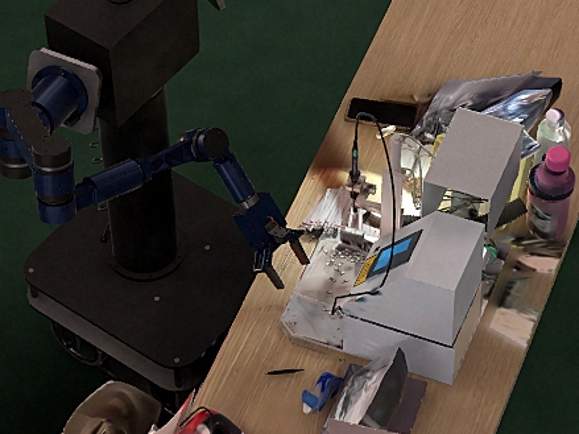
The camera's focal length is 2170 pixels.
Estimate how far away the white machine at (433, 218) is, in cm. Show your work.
Real span: about 51.0 cm
Endpoints: (413, 373), (446, 130)
Span in pixels = sqrt((446 - 413)^2 + (373 - 130)^2) = 245 px
Depth = focal length * real span / span in pixels = 2170 * 51.0 / 245 = 451.7 cm
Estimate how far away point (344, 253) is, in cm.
474.2
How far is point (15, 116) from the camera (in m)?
4.30
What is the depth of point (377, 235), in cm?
477.2
